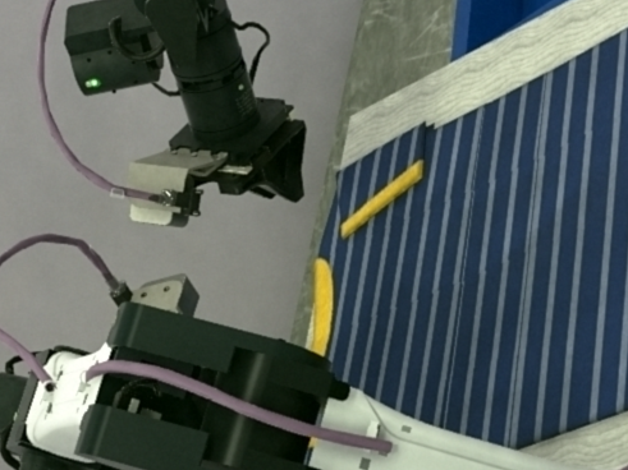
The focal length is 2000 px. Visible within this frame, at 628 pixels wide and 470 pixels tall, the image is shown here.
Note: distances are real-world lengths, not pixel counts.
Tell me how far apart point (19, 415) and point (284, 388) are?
0.926 feet

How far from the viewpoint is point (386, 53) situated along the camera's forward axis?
1.951 meters

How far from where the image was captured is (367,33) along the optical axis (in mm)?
2002

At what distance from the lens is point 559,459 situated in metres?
1.305

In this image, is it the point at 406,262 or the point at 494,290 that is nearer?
the point at 494,290

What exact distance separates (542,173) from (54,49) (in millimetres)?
577

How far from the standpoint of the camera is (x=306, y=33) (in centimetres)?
199.3

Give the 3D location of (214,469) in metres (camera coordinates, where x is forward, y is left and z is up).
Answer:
(1.144, 0.057, -0.134)

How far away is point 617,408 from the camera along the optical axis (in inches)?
49.87

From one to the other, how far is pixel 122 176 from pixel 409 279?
1.309ft

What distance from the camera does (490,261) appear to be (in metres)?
1.456

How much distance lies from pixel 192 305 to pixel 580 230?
30.7cm

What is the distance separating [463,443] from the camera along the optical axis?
3.654 ft

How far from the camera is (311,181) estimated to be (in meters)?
1.954

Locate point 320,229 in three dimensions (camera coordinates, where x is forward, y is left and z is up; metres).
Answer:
(1.930, -0.006, 0.006)

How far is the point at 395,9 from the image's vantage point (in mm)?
1970

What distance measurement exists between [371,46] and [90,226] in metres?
0.361

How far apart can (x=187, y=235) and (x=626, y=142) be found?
60.1 cm

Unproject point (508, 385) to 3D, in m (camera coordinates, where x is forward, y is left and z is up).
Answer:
(1.378, -0.134, -0.103)
